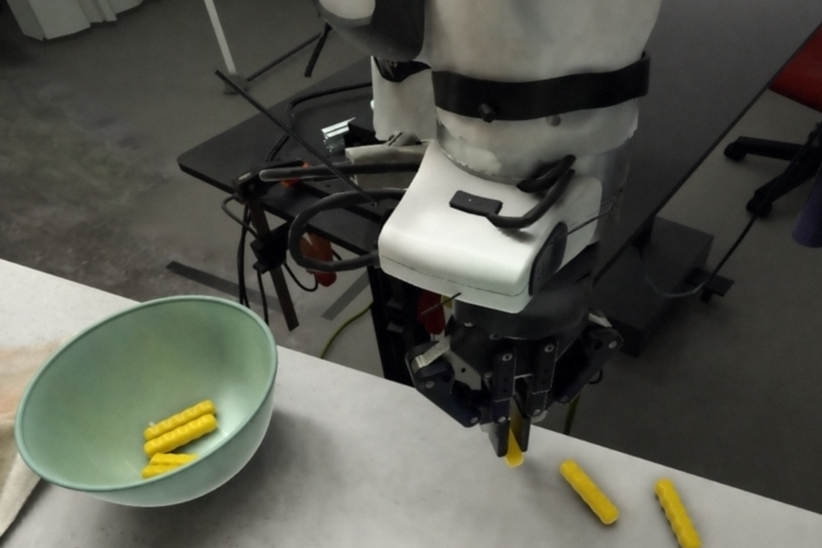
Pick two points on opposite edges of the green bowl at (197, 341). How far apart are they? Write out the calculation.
Real size ≈ 16.7 cm
Edges: (26, 386), (272, 411)
Size in pixels = √((272 - 26)² + (411 - 386)²) = 247 px
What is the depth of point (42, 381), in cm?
42.2
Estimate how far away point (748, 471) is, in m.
1.423
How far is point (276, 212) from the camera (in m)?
0.781
